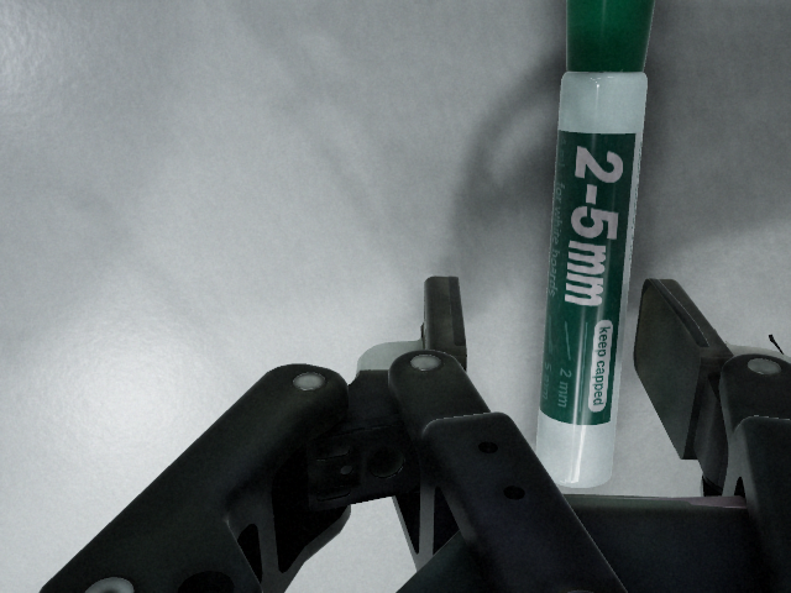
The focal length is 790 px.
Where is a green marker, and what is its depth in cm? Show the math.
Location: (602, 192)
Edges: (567, 486), (605, 72)
Size in pixels = sqrt((605 - 567)**2 + (486 - 72)**2) = 416 px
True size ~ 9.1 cm
Distance = focal length * true size / size in pixels = 790 * 9.1 / 416 = 17.3 cm
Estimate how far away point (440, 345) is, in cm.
13.8
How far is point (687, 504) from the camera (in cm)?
10.0
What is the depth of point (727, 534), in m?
0.094
